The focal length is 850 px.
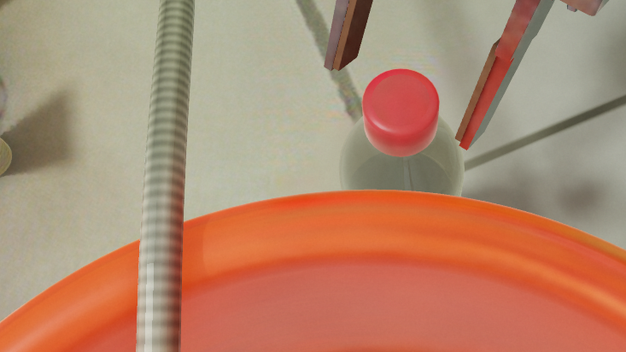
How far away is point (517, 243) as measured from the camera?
248 millimetres

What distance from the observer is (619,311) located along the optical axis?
24.0cm

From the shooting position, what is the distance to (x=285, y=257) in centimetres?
25.7

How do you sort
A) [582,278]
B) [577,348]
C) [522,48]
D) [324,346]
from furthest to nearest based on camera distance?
[324,346]
[522,48]
[577,348]
[582,278]

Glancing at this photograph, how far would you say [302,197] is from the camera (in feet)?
0.862

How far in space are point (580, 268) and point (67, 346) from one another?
0.153m

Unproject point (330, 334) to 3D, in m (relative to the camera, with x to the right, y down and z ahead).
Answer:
(0.007, 0.060, 0.319)

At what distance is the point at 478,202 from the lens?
0.258m

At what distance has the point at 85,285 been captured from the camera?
0.258 metres

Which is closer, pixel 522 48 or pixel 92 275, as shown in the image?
pixel 92 275

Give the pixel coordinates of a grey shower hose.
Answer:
(167,113)

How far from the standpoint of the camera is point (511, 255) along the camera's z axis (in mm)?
247

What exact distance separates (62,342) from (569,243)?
0.153 m

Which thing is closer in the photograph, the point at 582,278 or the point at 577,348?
the point at 582,278

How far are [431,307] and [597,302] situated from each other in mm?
62

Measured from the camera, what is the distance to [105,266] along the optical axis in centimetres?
26.0

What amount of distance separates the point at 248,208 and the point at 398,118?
9.6cm

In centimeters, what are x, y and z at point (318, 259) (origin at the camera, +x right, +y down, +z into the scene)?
(0.2, 2.5, 25.8)
